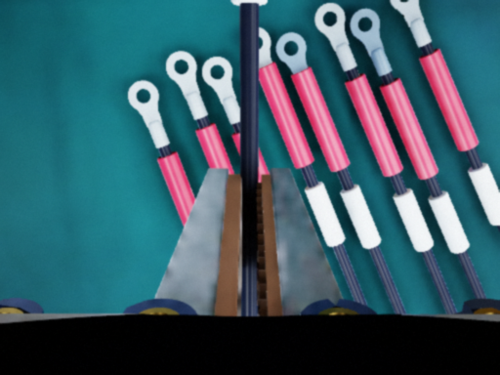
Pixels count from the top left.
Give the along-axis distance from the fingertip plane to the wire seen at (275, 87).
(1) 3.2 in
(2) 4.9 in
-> 1
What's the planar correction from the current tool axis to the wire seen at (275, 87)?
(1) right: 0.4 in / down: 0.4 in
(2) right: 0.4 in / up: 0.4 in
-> 2
